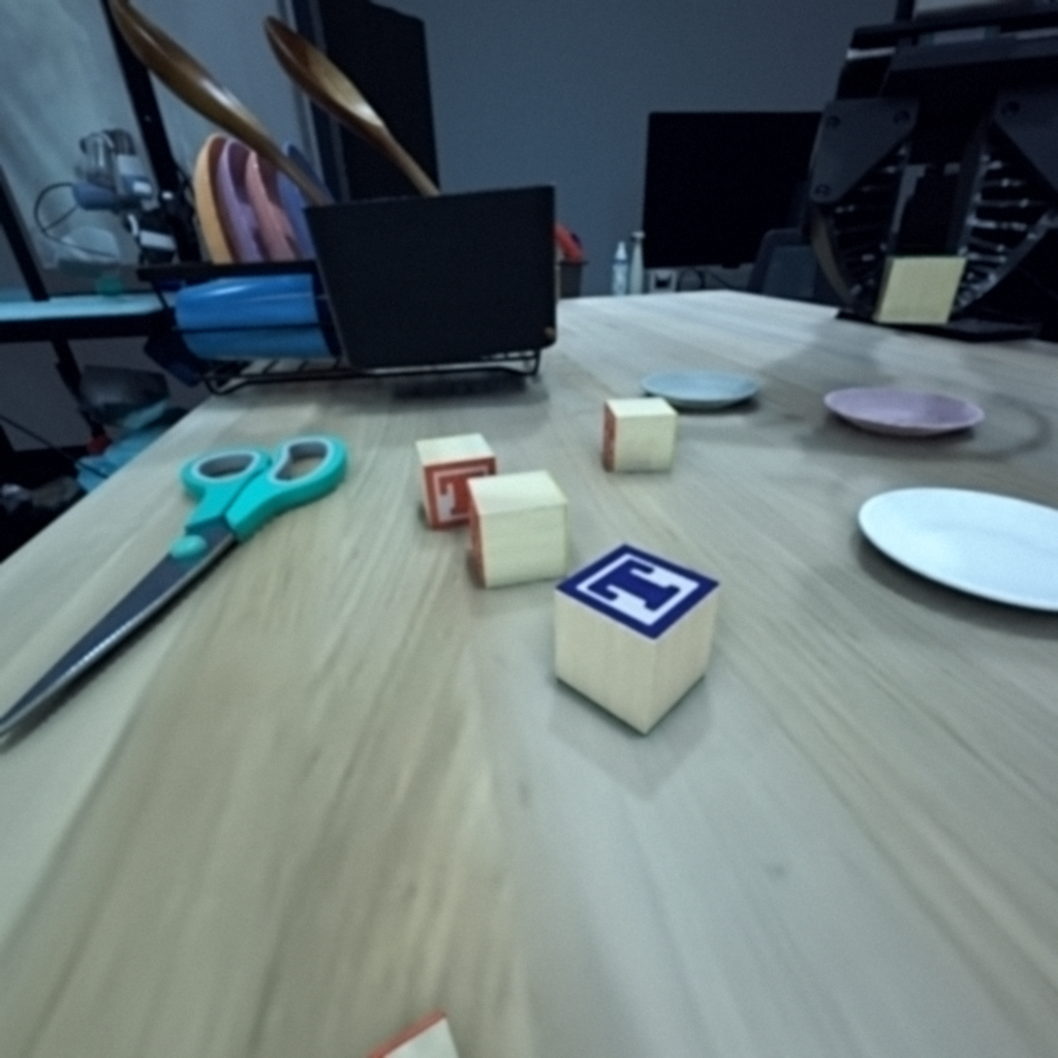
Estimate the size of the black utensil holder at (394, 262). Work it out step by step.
Actual size ≈ 14.6 cm
Edge pixels: (324, 288), (556, 267)
Apparent size = √((556 - 324)² + (288 - 267)²) = 233 px
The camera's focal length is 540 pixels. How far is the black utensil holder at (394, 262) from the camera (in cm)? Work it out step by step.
Distance = focal length · actual size / apparent size = 540 · 14.6 / 233 = 33.8 cm
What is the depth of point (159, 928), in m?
0.097
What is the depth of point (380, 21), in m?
1.492
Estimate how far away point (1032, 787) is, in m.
0.116
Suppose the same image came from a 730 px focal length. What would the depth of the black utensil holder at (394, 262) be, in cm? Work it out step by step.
Distance = focal length · actual size / apparent size = 730 · 14.6 / 233 = 45.7 cm
